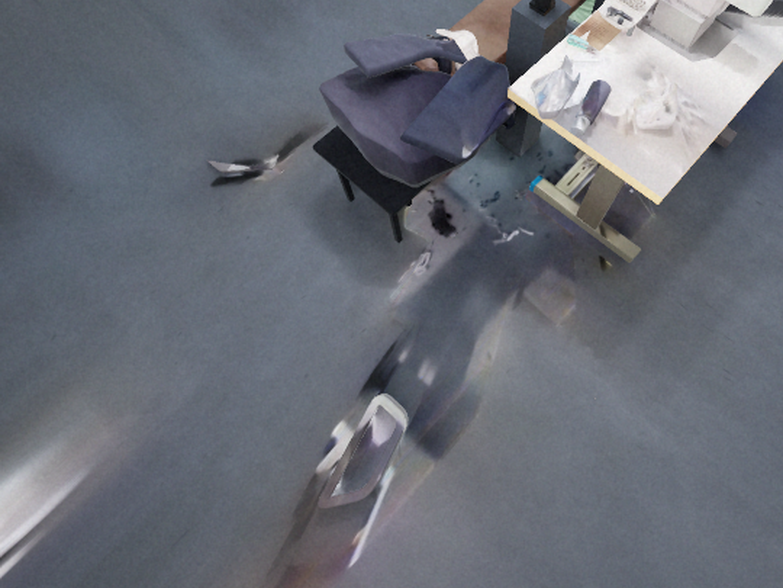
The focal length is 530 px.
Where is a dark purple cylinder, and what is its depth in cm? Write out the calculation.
Position in the image: (587, 116)
Edge pixels: (576, 136), (604, 80)
Size in pixels = sqrt((604 - 576)**2 + (136 - 80)**2) = 63 px
Real size ~ 19.1 cm
Depth = focal length * real size / size in pixels = 530 * 19.1 / 63 = 160.7 cm
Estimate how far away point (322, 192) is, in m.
2.292
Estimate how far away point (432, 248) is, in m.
2.195
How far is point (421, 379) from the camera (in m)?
1.980
